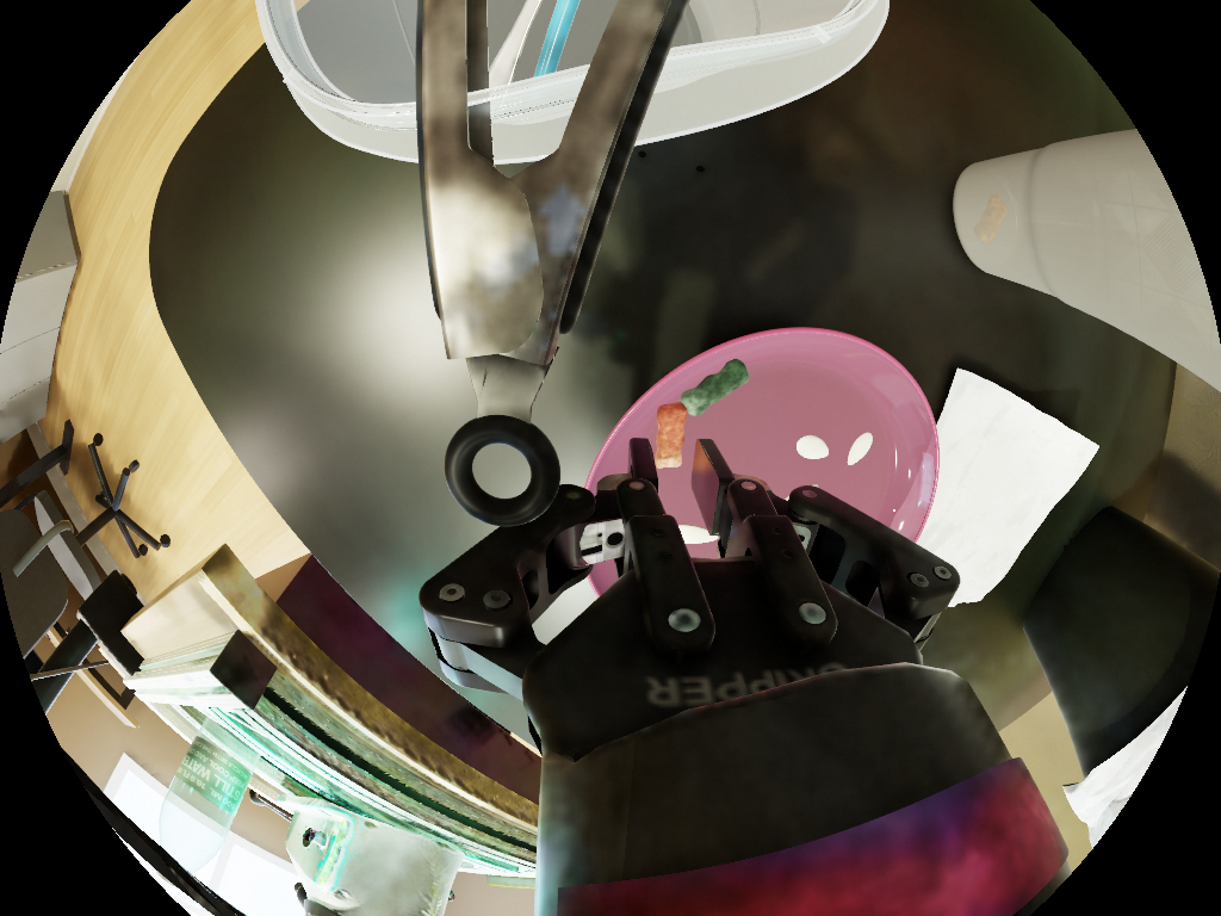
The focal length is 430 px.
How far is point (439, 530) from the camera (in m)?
0.21
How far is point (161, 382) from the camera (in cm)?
83.6
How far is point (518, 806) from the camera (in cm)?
31.9
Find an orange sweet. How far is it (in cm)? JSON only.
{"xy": [667, 451], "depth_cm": 17.8}
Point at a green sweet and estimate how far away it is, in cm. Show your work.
Location: (727, 383)
Edges: (685, 407), (746, 366)
Apparent span = √((746 - 685)² + (407 - 366)²) = 73 px
True span ≈ 3.0 cm
Depth = focal length × true span / apparent span = 430 × 3.0 / 73 = 17.7 cm
